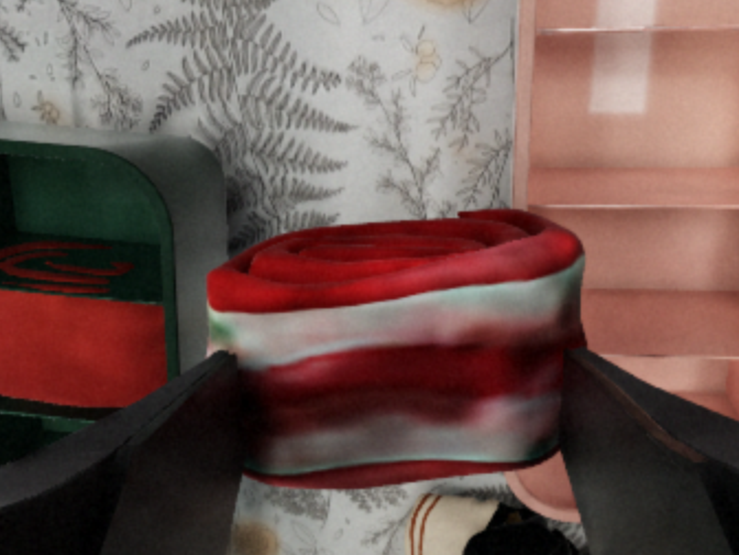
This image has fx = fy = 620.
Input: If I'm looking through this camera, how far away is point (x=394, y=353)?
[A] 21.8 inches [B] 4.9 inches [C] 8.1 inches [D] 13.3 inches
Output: B
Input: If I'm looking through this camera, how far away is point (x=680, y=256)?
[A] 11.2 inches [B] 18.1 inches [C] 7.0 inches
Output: A
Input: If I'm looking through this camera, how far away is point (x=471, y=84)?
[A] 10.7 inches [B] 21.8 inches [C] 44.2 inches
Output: A
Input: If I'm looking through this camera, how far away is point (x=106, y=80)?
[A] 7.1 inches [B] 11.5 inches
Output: B
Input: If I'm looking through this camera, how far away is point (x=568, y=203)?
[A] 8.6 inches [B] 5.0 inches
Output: A
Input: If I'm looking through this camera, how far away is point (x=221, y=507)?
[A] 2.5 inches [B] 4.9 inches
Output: B
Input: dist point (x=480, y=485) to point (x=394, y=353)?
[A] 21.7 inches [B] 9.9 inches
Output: B
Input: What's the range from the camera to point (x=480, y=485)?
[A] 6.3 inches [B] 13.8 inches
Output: B
